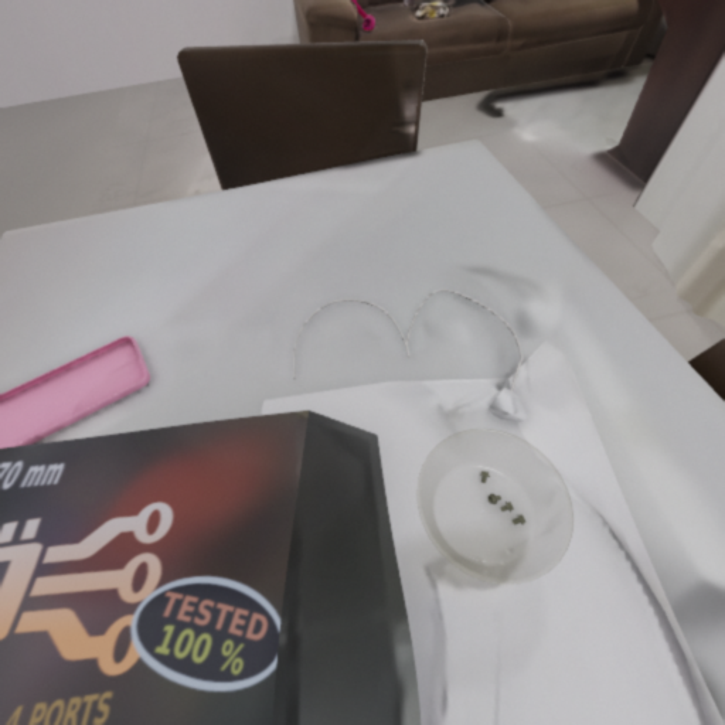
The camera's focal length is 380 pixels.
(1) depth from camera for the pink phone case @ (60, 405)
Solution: Roughly 40.0 centimetres from the viewpoint.
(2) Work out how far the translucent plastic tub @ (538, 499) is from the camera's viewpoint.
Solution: 26.3 centimetres, roughly.
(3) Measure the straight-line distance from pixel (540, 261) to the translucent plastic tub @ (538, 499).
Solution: Approximately 32.0 centimetres.
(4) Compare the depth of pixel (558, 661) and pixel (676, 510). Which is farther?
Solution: Pixel (676, 510), I'd say.
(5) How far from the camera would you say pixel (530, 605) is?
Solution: That's 24.0 centimetres.
